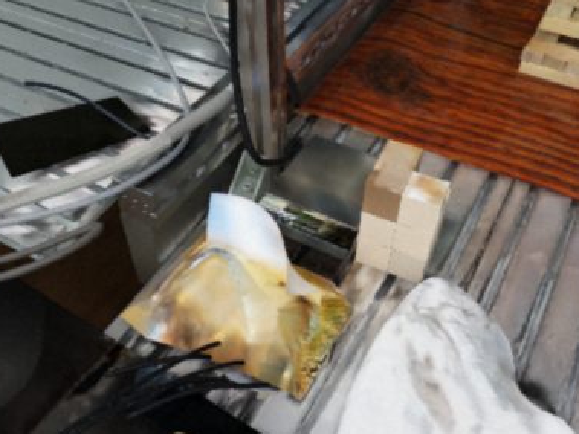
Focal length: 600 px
The white cloth at x=437, y=361 sits 44 cm from the camera.
The depth of point x=436, y=22 is 82 cm.
Of the pair point x=190, y=413 and point x=136, y=197, the one farther out is point x=136, y=197.
The camera sees the yellow bag at x=190, y=300 at a depth of 45 cm.
